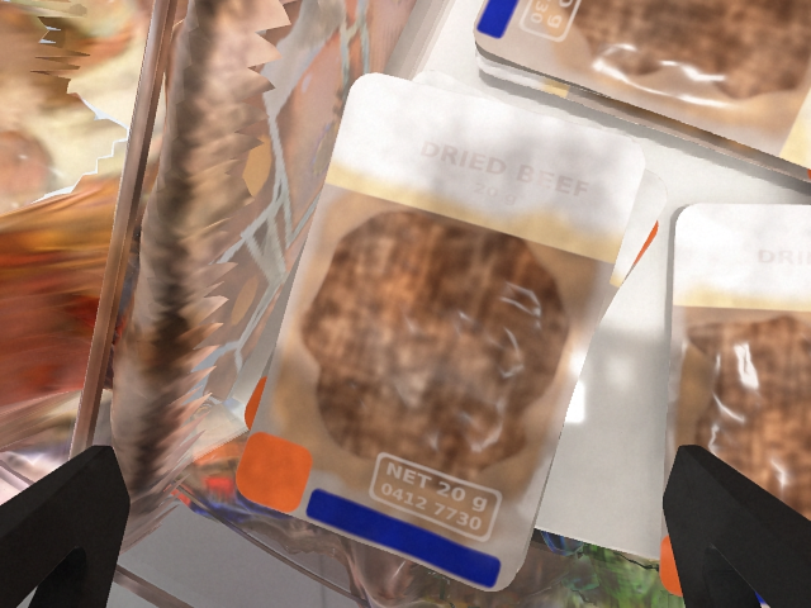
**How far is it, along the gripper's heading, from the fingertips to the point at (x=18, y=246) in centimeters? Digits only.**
2.4

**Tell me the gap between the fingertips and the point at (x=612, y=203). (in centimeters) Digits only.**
9.6

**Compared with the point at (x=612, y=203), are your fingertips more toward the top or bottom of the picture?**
Bottom

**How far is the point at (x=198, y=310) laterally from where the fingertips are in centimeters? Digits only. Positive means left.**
4.1

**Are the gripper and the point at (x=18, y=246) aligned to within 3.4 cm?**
No

